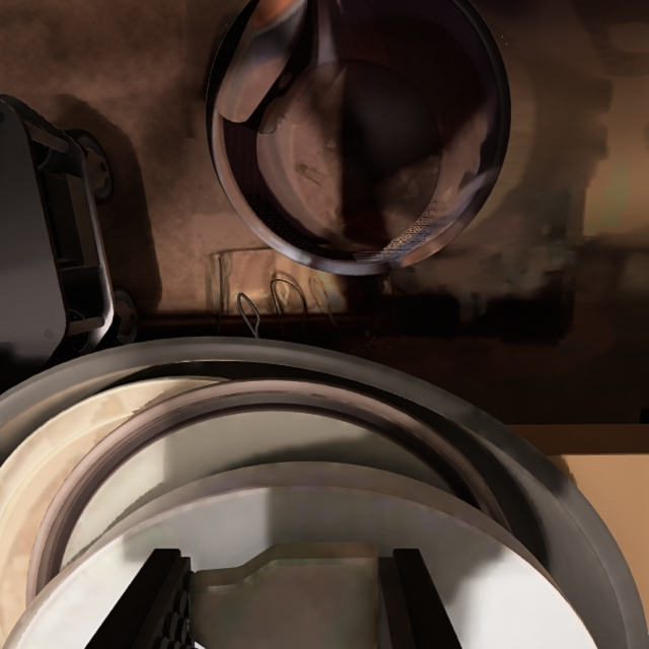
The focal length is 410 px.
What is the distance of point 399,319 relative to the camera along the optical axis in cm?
101.9

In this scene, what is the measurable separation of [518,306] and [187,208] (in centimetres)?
84.0

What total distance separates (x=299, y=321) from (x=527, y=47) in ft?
2.685

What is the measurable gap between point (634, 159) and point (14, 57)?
4.762ft

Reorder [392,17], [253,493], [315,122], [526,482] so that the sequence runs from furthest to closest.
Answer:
[315,122], [392,17], [526,482], [253,493]

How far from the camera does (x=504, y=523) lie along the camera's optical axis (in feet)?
0.349

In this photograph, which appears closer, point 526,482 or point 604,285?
point 526,482

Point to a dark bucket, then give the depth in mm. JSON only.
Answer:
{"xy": [345, 133], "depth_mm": 955}

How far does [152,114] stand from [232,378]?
3.377ft

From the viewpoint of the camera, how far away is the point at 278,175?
0.968 m

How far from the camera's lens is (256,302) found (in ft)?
3.306

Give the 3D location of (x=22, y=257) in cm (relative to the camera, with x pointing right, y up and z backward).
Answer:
(-44.3, 9.9, -60.4)

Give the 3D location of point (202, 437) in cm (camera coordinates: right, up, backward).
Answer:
(-3.1, -2.9, -10.4)

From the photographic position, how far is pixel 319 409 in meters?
0.104

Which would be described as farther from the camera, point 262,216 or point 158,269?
point 158,269

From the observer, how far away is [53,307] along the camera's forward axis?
614 millimetres

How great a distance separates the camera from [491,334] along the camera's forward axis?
1024 millimetres

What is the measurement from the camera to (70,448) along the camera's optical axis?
0.394 ft
